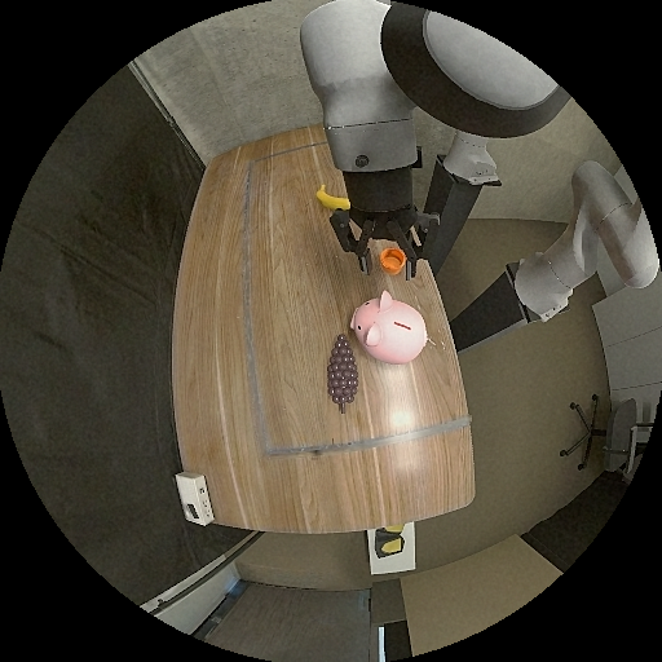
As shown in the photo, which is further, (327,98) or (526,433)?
(526,433)

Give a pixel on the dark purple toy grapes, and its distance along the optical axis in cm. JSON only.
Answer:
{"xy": [340, 362], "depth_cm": 43.8}

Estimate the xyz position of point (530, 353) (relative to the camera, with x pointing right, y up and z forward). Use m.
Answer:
(1.397, -0.158, 1.190)

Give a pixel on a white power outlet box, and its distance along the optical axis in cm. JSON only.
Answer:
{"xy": [197, 507], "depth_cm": 39.0}

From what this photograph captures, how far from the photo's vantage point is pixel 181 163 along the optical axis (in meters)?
0.662

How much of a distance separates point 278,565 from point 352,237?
199.9 centimetres

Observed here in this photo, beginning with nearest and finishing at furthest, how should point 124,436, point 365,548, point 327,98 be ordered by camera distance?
point 327,98 → point 124,436 → point 365,548

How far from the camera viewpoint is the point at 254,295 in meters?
0.563

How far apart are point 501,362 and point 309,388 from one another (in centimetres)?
136.8

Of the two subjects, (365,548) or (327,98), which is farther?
(365,548)

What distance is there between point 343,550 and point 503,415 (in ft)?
4.461

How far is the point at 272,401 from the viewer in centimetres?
48.8

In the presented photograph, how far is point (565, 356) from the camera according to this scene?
3.684 ft

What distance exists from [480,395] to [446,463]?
104.4cm

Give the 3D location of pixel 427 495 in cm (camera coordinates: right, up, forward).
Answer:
(21.1, -36.1, 38.6)

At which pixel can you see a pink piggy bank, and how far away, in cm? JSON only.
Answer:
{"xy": [389, 327], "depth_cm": 38.0}

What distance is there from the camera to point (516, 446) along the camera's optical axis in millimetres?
1049

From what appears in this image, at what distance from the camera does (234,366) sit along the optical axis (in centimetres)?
52.1

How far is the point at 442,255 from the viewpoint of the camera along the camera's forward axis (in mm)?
1069

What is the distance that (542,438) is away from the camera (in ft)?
3.331

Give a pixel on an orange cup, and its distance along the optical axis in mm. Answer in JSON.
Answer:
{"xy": [392, 264], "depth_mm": 531}
